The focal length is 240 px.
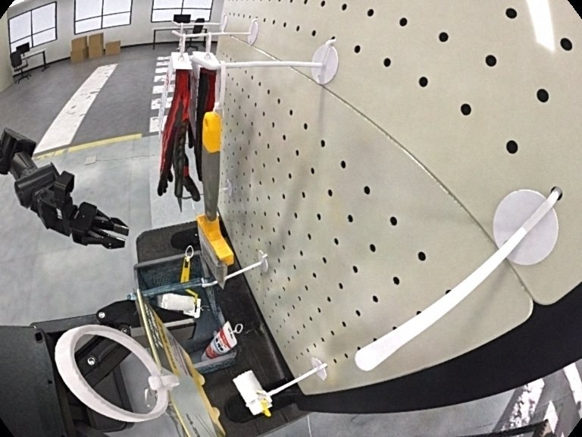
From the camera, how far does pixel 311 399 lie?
1.408 feet

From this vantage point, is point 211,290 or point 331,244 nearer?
point 331,244

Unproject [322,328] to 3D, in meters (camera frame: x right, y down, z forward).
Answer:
(0.035, 0.121, 0.248)

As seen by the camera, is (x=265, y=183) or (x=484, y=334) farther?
(x=265, y=183)

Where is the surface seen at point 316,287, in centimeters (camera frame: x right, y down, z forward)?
(2.6, 7.2, 24.3)

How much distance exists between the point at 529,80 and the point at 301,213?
215mm

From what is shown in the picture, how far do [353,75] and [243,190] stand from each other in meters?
0.274

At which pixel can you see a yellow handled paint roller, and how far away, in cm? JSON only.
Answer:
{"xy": [176, 301], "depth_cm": 58.8}

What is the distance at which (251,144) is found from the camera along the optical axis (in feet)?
1.059

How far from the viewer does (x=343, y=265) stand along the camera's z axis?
198 millimetres

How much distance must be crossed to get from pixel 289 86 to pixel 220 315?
0.499m

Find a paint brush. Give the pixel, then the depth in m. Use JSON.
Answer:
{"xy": [211, 166], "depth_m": 0.180}

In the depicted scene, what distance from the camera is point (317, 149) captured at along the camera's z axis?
198 millimetres

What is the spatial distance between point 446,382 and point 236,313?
2.060 ft

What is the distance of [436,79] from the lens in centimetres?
9.5

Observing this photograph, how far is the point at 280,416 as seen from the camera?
49.8 centimetres

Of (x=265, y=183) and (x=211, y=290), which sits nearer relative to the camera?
(x=265, y=183)

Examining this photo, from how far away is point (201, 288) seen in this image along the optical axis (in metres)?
0.701

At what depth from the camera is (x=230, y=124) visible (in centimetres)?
39.0
